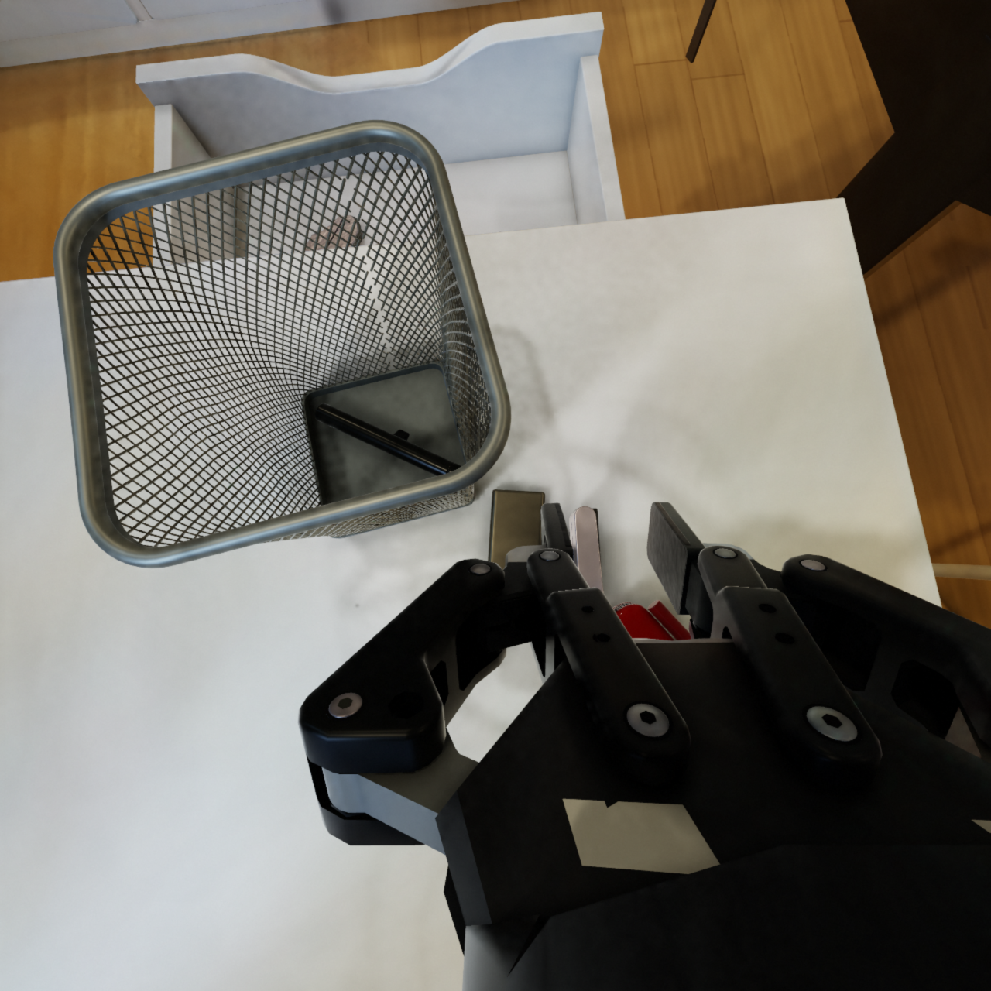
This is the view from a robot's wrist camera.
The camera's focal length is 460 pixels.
You're looking through the wrist camera. How would you move to aim straight at point (318, 88), in cm?
Answer: 17.7 cm to the left and 22.5 cm up, roughly.
How far must the jaws travel forward to reach the level of point (522, 90), in cm?
Answer: 28.2 cm.
My fingers vs the black cylinder: how far apart, left to right, in cm?
Answer: Around 6.8 cm to the left.
In the wrist-mounted camera's picture, how far above or below the tool's aim does the black cylinder appear, in cm?
Answer: Target offset 1.2 cm up.
Give the horizontal offset in the image from the fingertips to point (522, 90). I need it in cm.
Answer: Roughly 2.9 cm to the left.
How far is the fingertip position from point (364, 398), in cm?
Answer: The fingertips are 12.8 cm from point (364, 398).
wrist cam says up or down from the gripper axis for point (522, 90)?
Answer: It's up.
